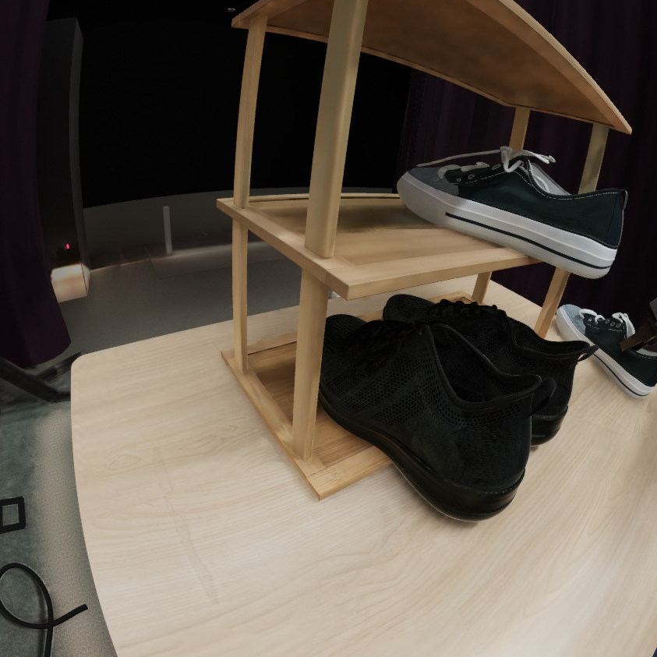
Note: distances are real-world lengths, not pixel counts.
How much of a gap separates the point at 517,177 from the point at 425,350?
0.607 feet

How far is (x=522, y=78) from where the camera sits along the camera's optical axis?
0.288 meters

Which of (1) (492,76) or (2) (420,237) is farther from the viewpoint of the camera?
(1) (492,76)

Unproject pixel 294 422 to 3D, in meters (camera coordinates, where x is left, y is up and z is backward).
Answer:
(0.028, -0.077, -0.291)

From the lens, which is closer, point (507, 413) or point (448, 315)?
point (507, 413)

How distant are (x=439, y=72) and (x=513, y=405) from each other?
0.408 m

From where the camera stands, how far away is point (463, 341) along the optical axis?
0.273 meters

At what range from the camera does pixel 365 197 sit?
0.410 metres

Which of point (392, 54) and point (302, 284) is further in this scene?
point (392, 54)

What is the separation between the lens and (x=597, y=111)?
0.301 meters

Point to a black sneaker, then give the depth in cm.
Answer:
(443,439), 24.3 cm

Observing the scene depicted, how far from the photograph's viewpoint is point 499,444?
0.725 ft

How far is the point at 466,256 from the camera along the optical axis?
247 millimetres

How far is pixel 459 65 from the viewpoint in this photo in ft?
1.031

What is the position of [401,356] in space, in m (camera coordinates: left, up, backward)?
(-0.058, -0.022, -0.282)

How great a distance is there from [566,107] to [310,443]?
517 mm

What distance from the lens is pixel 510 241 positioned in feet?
0.931

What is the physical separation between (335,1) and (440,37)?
14.6 cm
